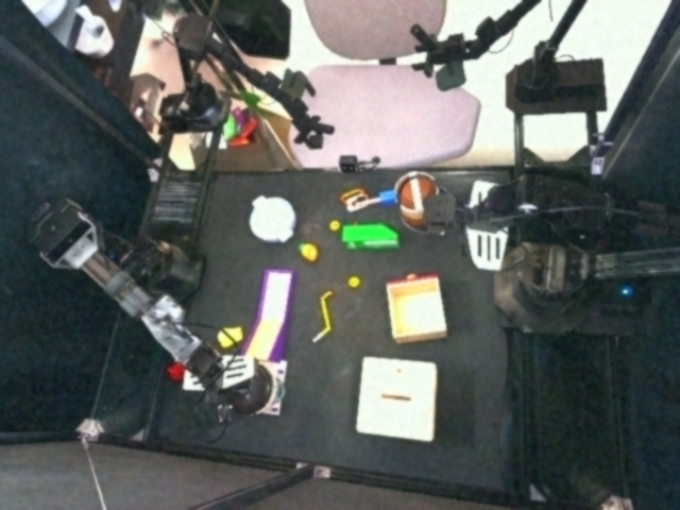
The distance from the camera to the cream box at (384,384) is 0.932 metres.
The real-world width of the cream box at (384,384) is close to 0.151 metres.
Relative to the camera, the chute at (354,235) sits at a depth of 1.110 metres.
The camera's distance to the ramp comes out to 1.086 metres.
